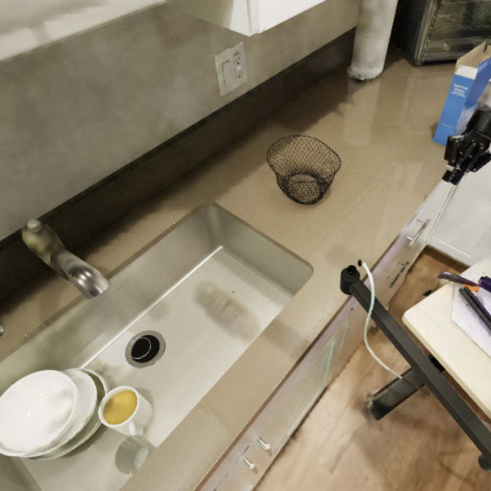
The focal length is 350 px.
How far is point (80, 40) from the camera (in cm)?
68.5
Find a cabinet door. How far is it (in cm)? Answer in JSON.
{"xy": [280, 433], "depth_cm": 115.3}
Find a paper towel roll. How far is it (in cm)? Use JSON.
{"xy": [376, 33], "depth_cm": 123.6}
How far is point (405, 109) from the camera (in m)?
1.246
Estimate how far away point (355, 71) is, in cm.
136.9
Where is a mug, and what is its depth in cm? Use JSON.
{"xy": [125, 407], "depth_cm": 78.1}
